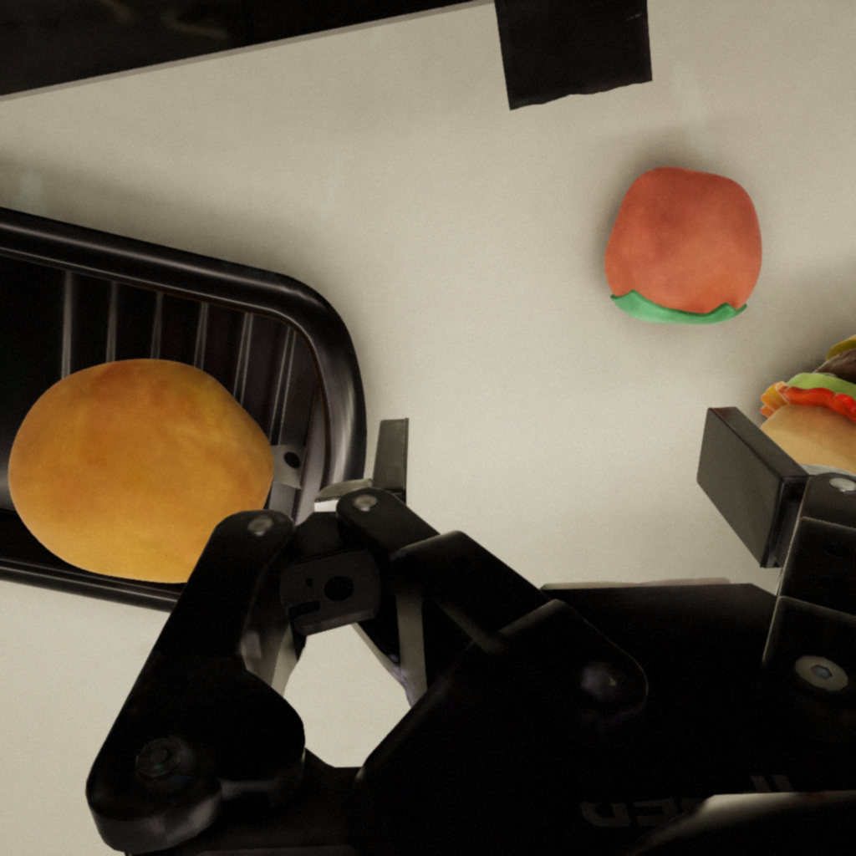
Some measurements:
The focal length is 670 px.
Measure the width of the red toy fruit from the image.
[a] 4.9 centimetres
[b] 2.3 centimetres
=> a
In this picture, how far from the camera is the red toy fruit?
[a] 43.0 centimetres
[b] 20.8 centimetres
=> b
